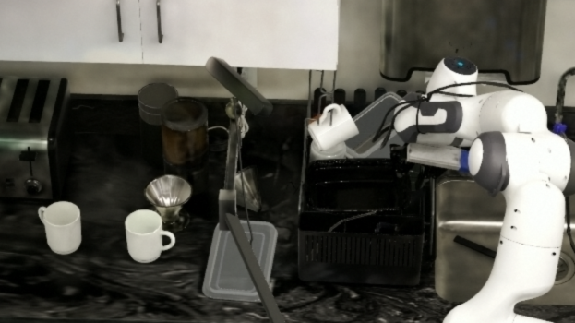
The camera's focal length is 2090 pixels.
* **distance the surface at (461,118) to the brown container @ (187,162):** 2.8 feet
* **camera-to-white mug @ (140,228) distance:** 14.8 feet
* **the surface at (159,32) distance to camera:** 13.7 feet
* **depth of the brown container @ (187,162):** 15.0 feet
